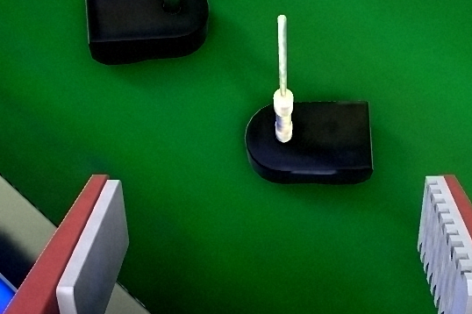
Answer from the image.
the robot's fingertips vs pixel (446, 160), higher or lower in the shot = Lower
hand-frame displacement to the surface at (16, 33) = Left by 10 centimeters, up by 1 centimeter, forward by 12 centimeters
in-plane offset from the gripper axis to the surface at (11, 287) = Left by 8 centimeters, down by 4 centimeters
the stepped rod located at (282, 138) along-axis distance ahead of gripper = 7 centimeters
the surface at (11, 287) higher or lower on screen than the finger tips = Lower
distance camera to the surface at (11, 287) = 19 centimeters
